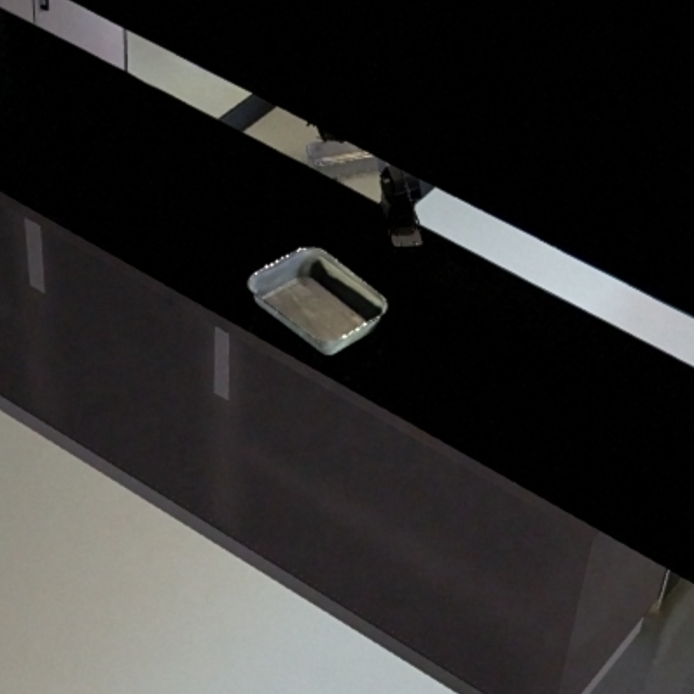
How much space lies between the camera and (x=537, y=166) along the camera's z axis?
3667 mm

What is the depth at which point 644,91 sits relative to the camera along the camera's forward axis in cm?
341.1

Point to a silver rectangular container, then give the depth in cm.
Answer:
(317, 277), 463.4 cm

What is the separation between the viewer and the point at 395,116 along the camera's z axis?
382.2 centimetres

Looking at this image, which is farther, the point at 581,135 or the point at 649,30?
the point at 581,135

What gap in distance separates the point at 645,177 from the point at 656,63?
0.24 metres

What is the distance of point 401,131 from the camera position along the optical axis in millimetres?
3838

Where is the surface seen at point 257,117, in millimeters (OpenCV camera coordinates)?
(-242, -621, 5370)

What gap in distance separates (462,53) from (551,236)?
15.49 inches

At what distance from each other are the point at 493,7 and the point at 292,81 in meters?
0.57

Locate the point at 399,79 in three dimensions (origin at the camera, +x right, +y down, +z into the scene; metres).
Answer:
(0.100, -0.509, 3.760)

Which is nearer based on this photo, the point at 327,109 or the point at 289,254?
the point at 327,109

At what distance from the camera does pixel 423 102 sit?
12.317ft

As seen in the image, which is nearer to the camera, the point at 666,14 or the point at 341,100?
the point at 666,14

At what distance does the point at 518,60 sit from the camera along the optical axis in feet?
11.64

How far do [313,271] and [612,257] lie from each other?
44.06 inches

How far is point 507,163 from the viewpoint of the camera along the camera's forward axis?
12.167 feet

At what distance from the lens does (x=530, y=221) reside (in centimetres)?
375.7
